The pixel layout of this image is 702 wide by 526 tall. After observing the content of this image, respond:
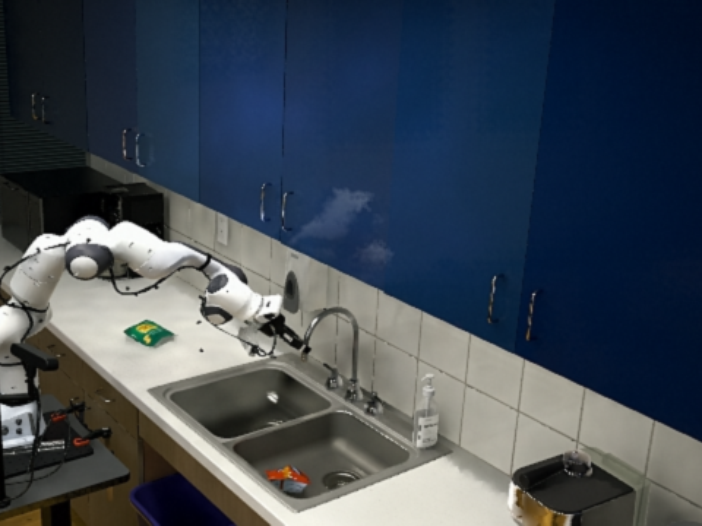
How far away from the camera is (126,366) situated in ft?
10.045

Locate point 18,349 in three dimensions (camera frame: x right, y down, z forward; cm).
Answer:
(-79.1, 20.7, 221.1)

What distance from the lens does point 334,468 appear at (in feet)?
9.015

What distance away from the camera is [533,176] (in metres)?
1.775

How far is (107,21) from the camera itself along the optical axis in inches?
126.75

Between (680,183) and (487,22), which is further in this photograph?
(487,22)

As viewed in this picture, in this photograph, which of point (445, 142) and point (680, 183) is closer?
point (680, 183)

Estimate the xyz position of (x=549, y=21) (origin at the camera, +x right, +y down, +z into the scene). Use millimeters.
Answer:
(370, -452, 1687)

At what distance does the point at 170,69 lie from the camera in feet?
9.523

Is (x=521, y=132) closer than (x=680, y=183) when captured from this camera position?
No

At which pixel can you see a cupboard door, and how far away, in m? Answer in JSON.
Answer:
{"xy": [476, 151], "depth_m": 1.889}

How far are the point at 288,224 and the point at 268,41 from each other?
49.1cm

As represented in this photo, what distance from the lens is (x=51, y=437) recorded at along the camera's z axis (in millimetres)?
2718

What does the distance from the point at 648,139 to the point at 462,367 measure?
115.9cm

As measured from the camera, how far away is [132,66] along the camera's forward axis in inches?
122.77

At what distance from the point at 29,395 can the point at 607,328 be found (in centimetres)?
135.7

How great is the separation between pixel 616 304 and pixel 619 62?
1.437 feet

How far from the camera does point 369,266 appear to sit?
2.241 metres
